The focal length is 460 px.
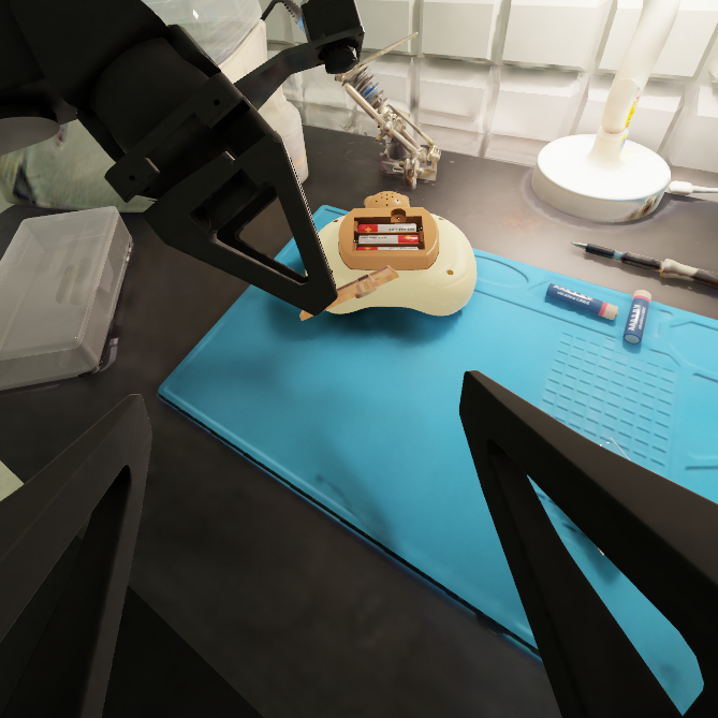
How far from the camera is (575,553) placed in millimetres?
272

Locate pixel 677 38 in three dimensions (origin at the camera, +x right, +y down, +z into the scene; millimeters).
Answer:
(251, -263, 343)

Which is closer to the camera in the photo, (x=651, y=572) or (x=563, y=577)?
(x=651, y=572)

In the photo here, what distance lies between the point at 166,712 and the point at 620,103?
799 millimetres

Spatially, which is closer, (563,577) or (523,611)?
(563,577)

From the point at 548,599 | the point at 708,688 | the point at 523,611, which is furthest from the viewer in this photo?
the point at 523,611

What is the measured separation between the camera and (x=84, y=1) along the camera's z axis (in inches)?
5.64

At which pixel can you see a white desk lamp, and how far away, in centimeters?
(574, 186), 38.1 centimeters

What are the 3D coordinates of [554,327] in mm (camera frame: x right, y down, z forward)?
(128, -35, 340)

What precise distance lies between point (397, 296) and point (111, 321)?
0.229 metres

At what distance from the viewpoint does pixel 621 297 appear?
1.152 ft

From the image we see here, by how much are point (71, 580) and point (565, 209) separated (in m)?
0.419

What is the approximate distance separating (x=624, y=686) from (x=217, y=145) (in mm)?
219

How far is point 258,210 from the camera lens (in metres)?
0.228

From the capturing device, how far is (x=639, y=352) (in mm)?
329

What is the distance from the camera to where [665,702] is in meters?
0.096

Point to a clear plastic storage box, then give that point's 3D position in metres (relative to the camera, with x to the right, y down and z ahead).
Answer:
(49, 306), at (-0.232, -0.045, 0.307)

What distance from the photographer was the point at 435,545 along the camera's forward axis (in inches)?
10.73

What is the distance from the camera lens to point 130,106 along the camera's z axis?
166mm
